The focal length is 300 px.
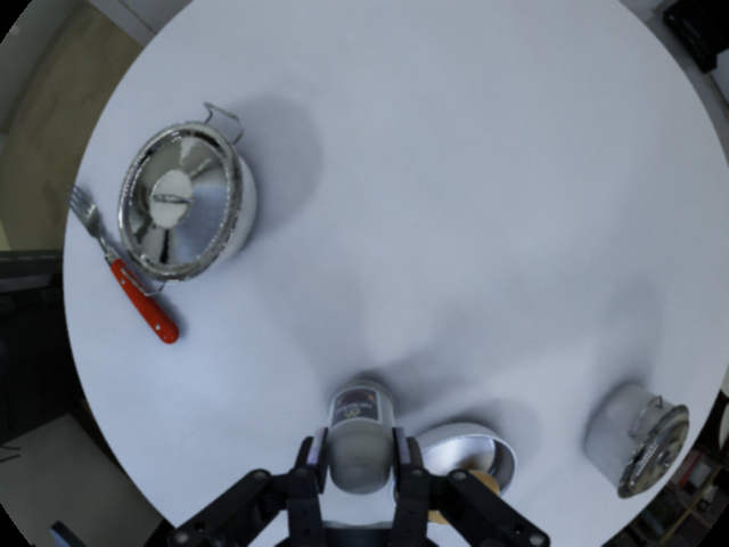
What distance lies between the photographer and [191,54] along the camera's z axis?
17.8 centimetres

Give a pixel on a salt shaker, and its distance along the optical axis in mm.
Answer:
(354, 416), 146 mm

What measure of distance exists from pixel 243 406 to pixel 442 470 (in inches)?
6.57

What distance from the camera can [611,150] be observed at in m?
0.179

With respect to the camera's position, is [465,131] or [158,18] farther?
[158,18]

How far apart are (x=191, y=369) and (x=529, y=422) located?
0.275m

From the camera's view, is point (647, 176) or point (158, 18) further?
point (158, 18)

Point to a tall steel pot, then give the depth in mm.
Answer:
[637, 411], 153 mm

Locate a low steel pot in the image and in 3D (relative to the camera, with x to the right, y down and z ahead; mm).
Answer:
(238, 228), at (-75, -27, 165)

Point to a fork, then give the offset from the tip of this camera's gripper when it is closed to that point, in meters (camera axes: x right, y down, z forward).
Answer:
(147,309), offset (-0.161, -0.069, 0.026)

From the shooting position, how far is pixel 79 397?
908 mm

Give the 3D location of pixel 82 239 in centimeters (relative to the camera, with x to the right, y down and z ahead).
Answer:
(-27.0, -3.2, 19.2)

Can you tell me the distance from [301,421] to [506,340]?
0.528 feet

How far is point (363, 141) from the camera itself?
184mm

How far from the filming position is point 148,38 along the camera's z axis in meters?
0.626

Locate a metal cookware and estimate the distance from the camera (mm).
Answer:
(170,212), 149 mm

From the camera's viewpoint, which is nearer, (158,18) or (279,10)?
(279,10)

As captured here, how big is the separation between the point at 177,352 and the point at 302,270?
0.412 ft

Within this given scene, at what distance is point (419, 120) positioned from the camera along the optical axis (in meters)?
0.182

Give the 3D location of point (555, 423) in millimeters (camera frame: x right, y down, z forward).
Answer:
(165, 130, 197)

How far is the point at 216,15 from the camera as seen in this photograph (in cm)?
17.5

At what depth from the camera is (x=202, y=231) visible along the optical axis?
5.96 inches
